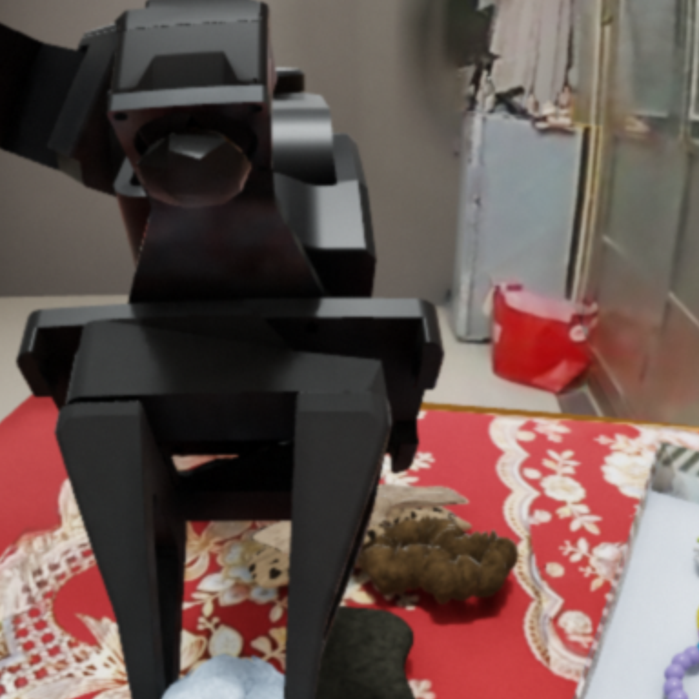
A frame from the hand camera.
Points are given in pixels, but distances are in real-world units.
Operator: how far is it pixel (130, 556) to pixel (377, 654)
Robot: 6.7 inches
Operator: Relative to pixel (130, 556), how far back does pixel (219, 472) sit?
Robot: 2.1 inches
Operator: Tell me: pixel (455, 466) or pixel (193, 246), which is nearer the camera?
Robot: pixel (193, 246)
